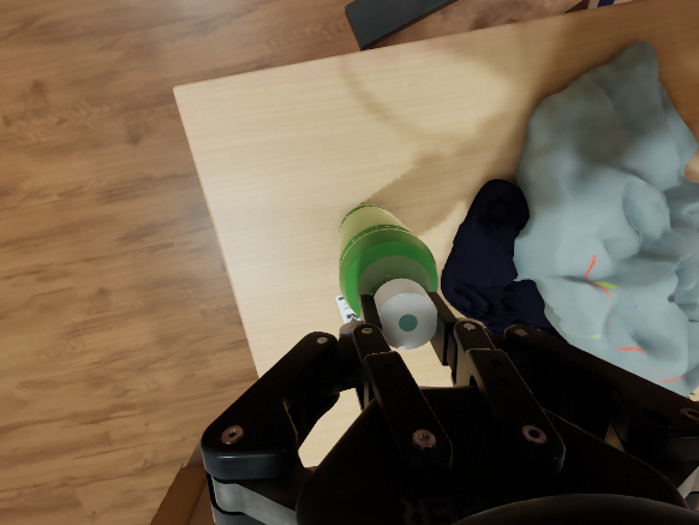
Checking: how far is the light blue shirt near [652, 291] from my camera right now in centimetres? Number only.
25.5
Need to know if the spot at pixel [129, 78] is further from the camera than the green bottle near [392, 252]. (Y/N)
Y
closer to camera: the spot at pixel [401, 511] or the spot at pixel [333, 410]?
spot at pixel [401, 511]
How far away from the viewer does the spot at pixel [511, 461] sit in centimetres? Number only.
7.4
